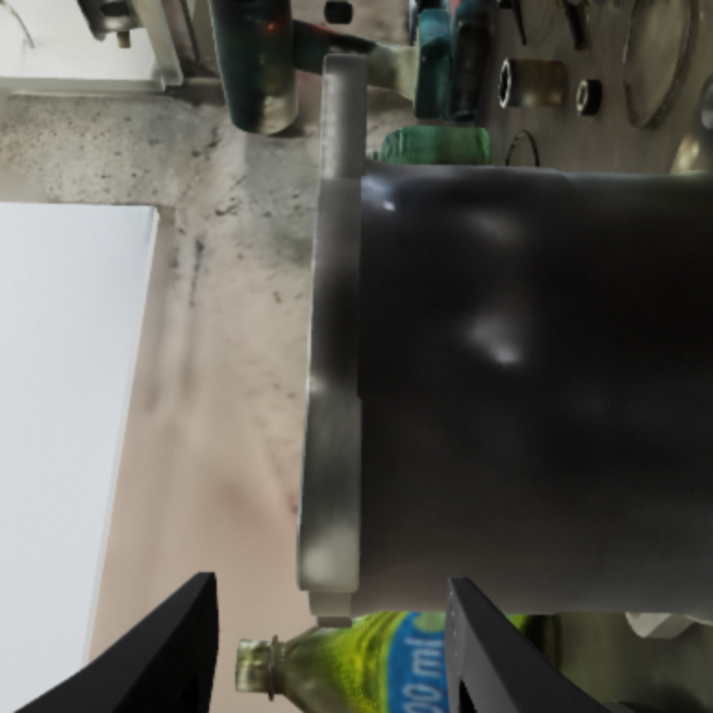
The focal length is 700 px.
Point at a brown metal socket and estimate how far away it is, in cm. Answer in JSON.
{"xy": [532, 76], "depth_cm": 33.3}
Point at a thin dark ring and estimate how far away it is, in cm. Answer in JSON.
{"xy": [680, 63], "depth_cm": 21.3}
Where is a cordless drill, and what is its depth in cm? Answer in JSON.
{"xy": [263, 36], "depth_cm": 52.1}
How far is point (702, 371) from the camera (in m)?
0.14
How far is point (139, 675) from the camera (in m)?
0.07
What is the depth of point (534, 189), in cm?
15.8
